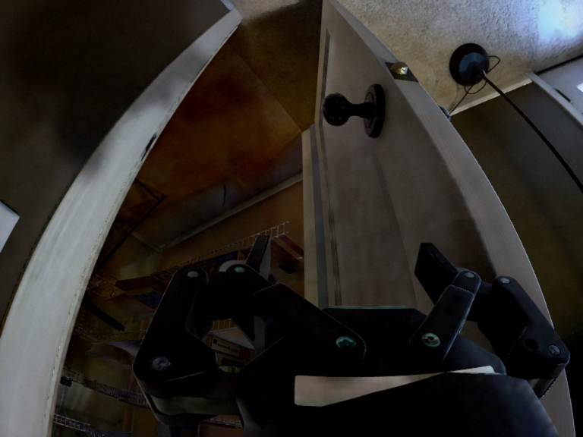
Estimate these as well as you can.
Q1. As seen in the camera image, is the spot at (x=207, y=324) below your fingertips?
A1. Yes.

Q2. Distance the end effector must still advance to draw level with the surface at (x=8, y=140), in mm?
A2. Along the gripper's pointing direction, the surface at (x=8, y=140) lies ahead of the fingertips by 31 millimeters.

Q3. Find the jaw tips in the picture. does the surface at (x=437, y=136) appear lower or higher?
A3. In the picture, the surface at (x=437, y=136) appears higher than the jaw tips.

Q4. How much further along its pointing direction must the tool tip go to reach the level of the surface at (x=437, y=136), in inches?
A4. The remaining forward travel before the fingers are even with the surface at (x=437, y=136) is 2.2 inches.

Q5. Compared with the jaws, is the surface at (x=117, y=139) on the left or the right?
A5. To reach the surface at (x=117, y=139), the hand has to go left.

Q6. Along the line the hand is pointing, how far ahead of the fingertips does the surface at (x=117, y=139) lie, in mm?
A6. The surface at (x=117, y=139) lies ahead of the gripper tips, along the gripper axis, by 158 millimeters.

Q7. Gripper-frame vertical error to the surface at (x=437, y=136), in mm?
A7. The up/down move of the end effector in its own frame that lines it up with the surface at (x=437, y=136) is 65 millimeters up.

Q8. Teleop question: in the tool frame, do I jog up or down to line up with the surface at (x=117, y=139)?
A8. For pointing at the surface at (x=117, y=139), the required vertical shift in the gripper frame is up.

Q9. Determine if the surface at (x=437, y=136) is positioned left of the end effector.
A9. no

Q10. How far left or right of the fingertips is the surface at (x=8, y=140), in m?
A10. The left/right gap between the gripper fingers and the surface at (x=8, y=140) measures 0.325 meters to the left.

